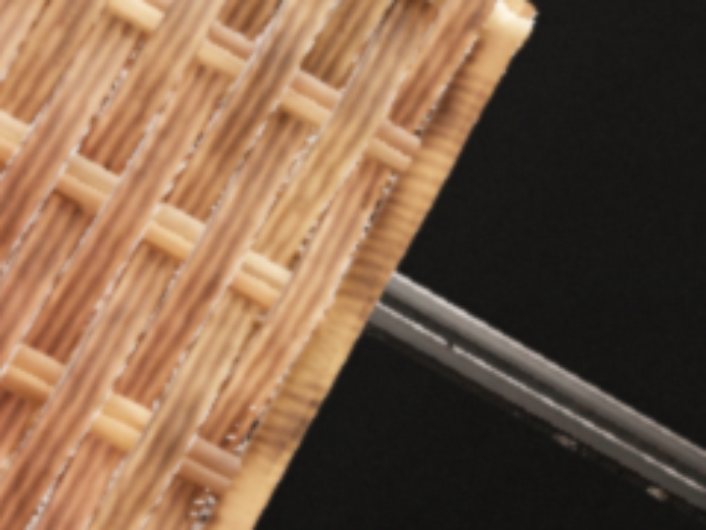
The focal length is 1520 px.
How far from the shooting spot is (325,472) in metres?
1.323

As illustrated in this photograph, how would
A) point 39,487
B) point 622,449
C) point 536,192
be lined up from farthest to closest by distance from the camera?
1. point 536,192
2. point 622,449
3. point 39,487

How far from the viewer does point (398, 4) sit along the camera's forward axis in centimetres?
20.8

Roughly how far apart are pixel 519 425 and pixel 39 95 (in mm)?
1214

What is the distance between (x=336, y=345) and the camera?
0.659ft

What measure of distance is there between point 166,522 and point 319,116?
0.187 feet

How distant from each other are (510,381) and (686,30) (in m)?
0.543

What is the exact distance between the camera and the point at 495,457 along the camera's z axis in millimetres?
1374

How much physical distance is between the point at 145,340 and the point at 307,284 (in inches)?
0.88

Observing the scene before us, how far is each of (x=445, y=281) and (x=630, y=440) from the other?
13.31 inches

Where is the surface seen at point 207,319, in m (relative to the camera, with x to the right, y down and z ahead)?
(-0.019, 0.007, 0.199)

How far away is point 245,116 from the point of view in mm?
199

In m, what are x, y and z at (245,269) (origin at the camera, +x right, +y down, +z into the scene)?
(-0.014, 0.001, 0.200)

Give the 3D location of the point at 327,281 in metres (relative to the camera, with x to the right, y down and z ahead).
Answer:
(-0.003, 0.002, 0.201)

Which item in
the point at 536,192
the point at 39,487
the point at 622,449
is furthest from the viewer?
the point at 536,192

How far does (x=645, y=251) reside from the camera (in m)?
1.424

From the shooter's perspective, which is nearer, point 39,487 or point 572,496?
point 39,487

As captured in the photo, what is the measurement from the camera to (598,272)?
4.610ft

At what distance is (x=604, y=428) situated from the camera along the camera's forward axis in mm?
1046

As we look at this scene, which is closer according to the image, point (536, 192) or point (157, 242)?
point (157, 242)

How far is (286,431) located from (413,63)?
0.172 feet

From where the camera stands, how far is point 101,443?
19.5 centimetres
